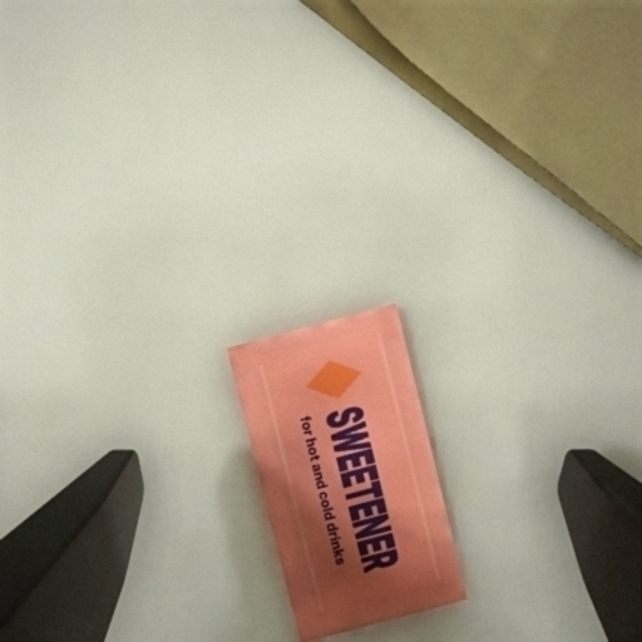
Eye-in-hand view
Question: For this image, is the camera closer to point (113, 514) or not, when compared with point (275, 317)?
Answer: Yes

Question: Report the depth value at the pink packet @ (381, 546). (Unit: m) A rough figure will do. Use a full sentence.
Answer: The pink packet @ (381, 546) has a depth from the camera of 0.12 m.

Question: Tell me how far into the scene point (216, 143) sits, measured from the camera. (Unit: m) A rough figure will do. Tell me briefly.
Answer: In camera coordinates, point (216, 143) has a depth of 0.12 m.

Question: How far into the scene is point (109, 20), counting from the camera in m? A rough figure will do. Tell me briefly.
Answer: The photo places point (109, 20) at a depth of 0.12 m.

Question: What's the depth to point (436, 251) in m? A rough figure will do. Tell me briefly.
Answer: Point (436, 251) sits 0.12 m from the camera.

Question: Say how far point (113, 514) is from the pink packet @ (381, 546). (Unit: m) A rough figure will do. Use a full sentence.
Answer: As the crow flies, point (113, 514) to the pink packet @ (381, 546) is 0.06 m.

Question: For this image, determine the depth of point (371, 329). (Unit: m) A rough figure will do. Use a full sentence.
Answer: Seen from the camera, point (371, 329) lies at a depth of 0.12 m.

Question: Estimate depth: point (172, 29). (Unit: m) A rough figure will do. Tell me briefly.
Answer: Point (172, 29) appears at a camera distance of 0.12 m.

